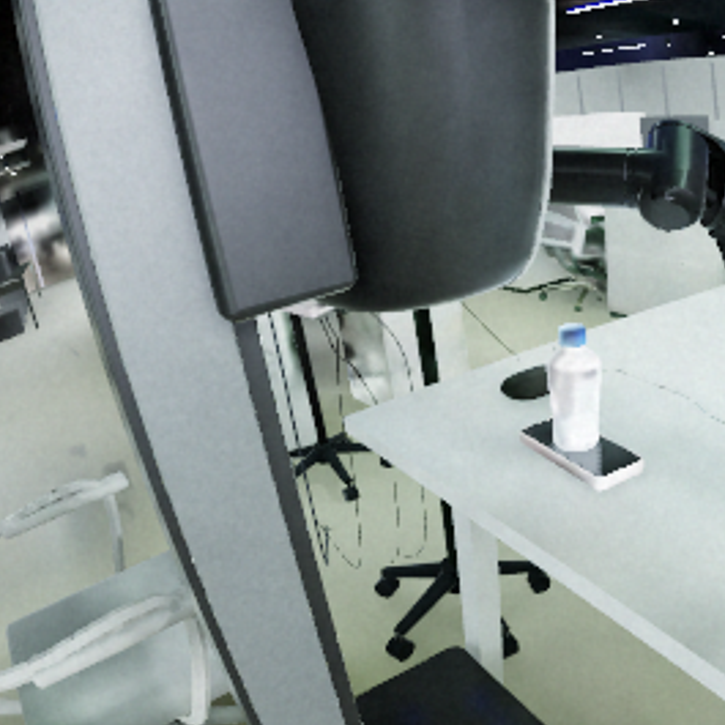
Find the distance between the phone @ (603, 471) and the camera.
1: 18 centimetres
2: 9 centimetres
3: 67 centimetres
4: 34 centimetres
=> 3
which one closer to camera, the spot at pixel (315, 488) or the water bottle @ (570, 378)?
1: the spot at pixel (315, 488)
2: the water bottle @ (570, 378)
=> 2
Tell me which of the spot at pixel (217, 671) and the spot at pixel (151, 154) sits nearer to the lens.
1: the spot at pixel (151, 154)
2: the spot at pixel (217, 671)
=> 1
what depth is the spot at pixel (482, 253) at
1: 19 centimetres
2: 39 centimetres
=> 2
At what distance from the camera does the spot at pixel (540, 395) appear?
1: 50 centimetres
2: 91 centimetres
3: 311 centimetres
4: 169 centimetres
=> 2
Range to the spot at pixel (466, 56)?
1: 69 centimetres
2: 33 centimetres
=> 2
